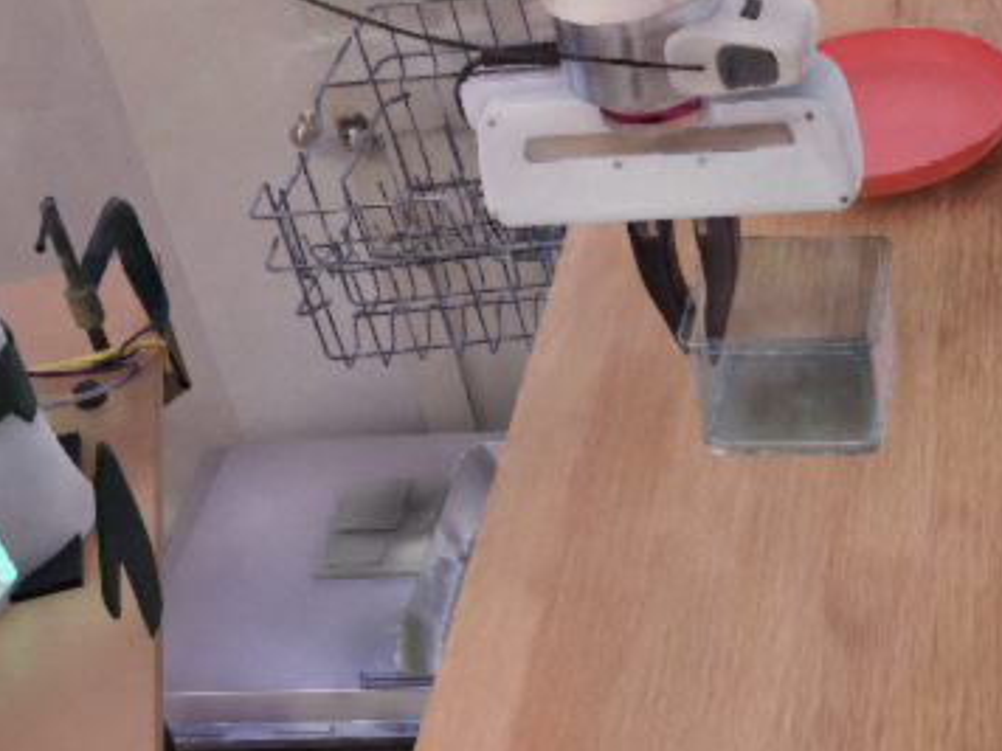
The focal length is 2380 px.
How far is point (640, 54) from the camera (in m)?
1.159
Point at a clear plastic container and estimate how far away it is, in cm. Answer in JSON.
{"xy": [826, 305], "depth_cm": 134.7}
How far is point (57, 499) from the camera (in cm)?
155.7
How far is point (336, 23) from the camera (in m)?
2.263
